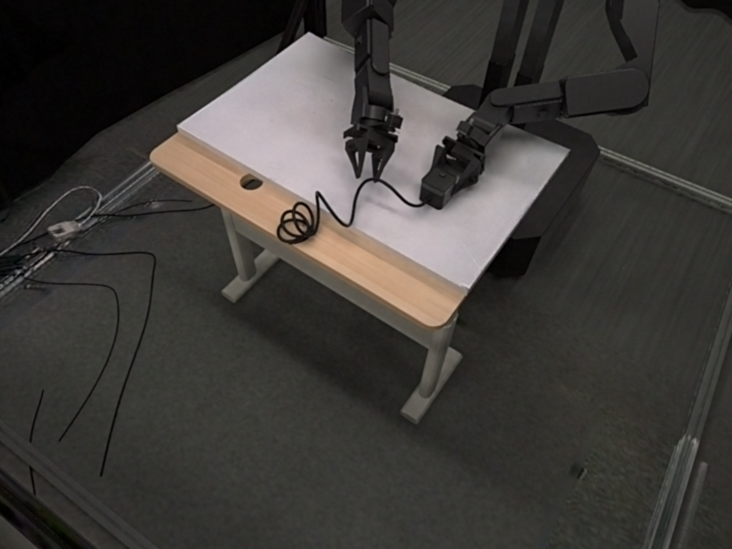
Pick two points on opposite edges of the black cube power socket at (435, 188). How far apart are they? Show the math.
Physical size ≈ 8.0 cm
Endpoints: (428, 205), (445, 170)
Size in the image = sqrt((445 - 428)^2 + (205 - 170)^2) = 39 px
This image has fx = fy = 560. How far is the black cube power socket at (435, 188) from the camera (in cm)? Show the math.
Depth = focal length * physical size / size in the image = 560 * 8.0 / 39 = 114.9 cm
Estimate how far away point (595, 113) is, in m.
1.186
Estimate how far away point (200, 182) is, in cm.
126.7
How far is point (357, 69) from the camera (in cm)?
123.9
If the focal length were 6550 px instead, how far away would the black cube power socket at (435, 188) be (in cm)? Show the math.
Depth = focal length * physical size / size in the image = 6550 * 8.0 / 39 = 1343.6 cm
